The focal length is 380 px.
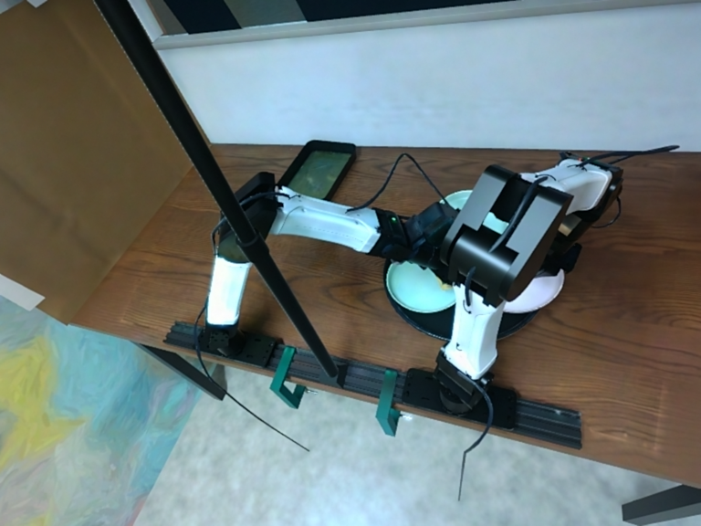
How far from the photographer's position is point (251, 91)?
4.107 feet

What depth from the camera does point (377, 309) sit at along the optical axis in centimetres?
89.6

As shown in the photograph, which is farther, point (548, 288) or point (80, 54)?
point (80, 54)

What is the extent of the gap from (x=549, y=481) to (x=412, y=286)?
880mm

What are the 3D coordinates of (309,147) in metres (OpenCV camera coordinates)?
(-0.138, -0.391, 1.304)

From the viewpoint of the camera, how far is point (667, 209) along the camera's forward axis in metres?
0.90

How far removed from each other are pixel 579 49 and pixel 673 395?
750mm

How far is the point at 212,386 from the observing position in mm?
1564

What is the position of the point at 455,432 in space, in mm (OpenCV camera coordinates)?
(375, 608, 1382)

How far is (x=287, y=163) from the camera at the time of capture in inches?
51.87

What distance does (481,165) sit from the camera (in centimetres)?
111.4

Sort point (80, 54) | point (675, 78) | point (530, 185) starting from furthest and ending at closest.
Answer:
1. point (80, 54)
2. point (675, 78)
3. point (530, 185)

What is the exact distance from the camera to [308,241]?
107.4cm

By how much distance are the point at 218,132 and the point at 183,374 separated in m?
0.91

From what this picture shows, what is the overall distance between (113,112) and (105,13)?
1.04 metres

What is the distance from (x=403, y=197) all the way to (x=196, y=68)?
0.80 metres

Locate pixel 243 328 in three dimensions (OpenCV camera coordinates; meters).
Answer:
(-0.263, 0.160, 0.942)

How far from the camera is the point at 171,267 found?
3.698 feet

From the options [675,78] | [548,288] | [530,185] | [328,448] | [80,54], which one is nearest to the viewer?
[530,185]

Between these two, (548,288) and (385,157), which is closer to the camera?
(548,288)

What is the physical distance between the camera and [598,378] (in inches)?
27.93

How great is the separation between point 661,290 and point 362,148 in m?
0.89
